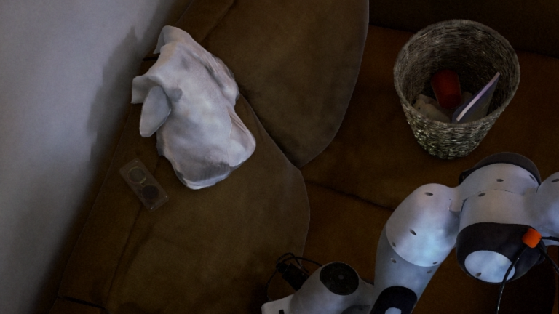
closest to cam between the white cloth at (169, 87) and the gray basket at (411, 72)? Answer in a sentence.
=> Of the two, the white cloth at (169, 87) and the gray basket at (411, 72), the one nearest the camera is the white cloth.
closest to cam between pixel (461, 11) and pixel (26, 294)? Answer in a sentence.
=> Of the two, pixel (461, 11) and pixel (26, 294), the one nearest the camera is pixel (26, 294).
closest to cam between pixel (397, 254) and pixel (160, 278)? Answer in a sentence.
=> Of the two, pixel (397, 254) and pixel (160, 278), the one nearest the camera is pixel (397, 254).
